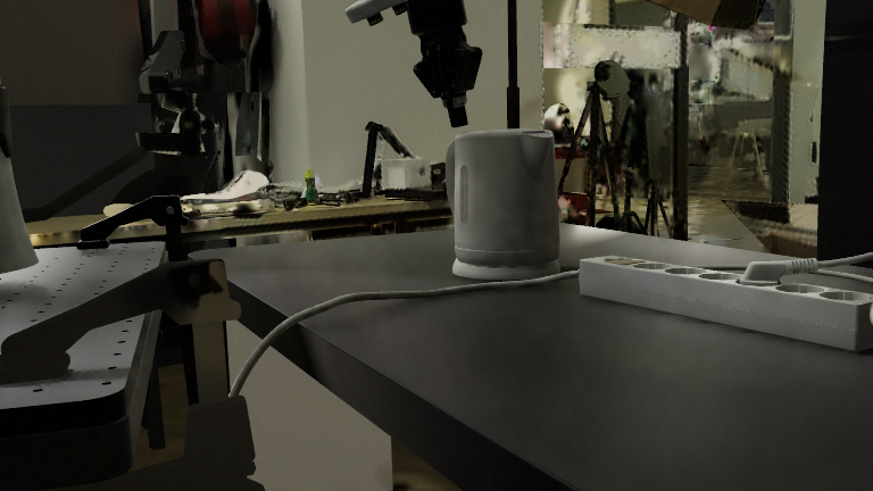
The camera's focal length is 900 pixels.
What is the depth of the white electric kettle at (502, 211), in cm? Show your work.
True span: about 16.2 cm
Edge pixels: (498, 129), (506, 265)
Apparent span = sqrt((506 - 498)^2 + (265 - 129)^2) = 136 px
Depth = focal length * true span / apparent span = 900 * 16.2 / 136 = 107.2 cm
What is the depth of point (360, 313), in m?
0.910
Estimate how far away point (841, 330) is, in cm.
70.9
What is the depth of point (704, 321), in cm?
83.3
